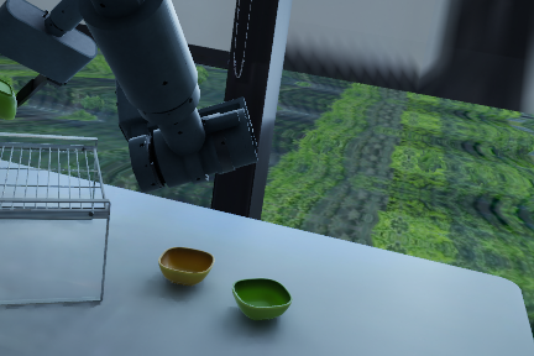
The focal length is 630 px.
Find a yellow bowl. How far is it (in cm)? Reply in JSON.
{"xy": [188, 266], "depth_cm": 114.9}
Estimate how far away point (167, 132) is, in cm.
66.3
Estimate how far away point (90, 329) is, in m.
0.93
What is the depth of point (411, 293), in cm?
118.8
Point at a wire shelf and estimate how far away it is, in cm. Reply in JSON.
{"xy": [97, 214], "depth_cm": 96.9}
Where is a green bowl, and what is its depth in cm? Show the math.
Location: (270, 298)
Endpoints: (235, 299), (292, 299)
Apparent size = 292 - 235 = 57 px
Real size: about 9.7 cm
Depth = focal length * real size / apparent size = 630 * 9.7 / 57 = 107.2 cm
